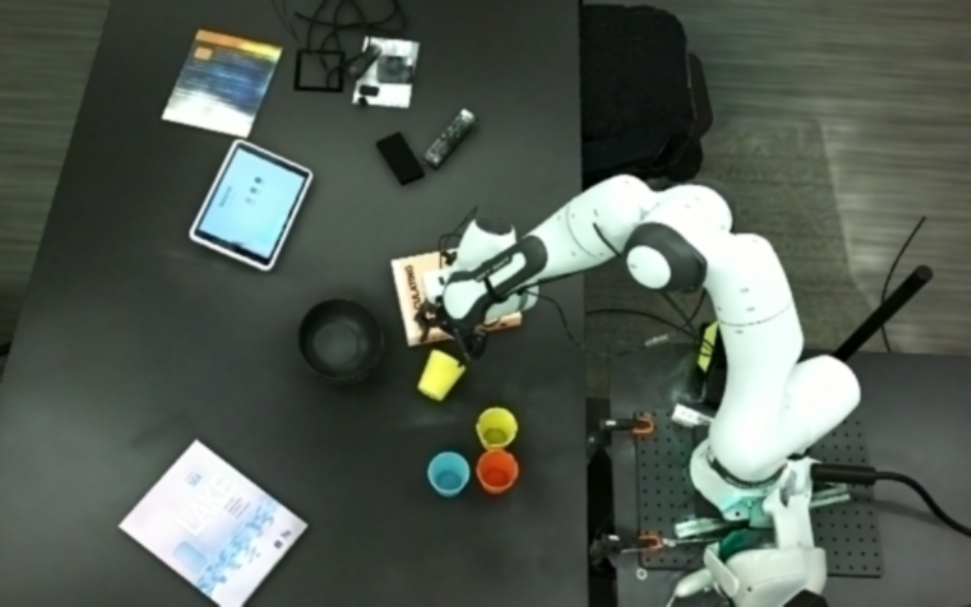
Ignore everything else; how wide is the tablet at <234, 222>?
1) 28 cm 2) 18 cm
2

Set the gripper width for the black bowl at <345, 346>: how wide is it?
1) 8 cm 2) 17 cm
2

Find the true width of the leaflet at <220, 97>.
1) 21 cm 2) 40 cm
1

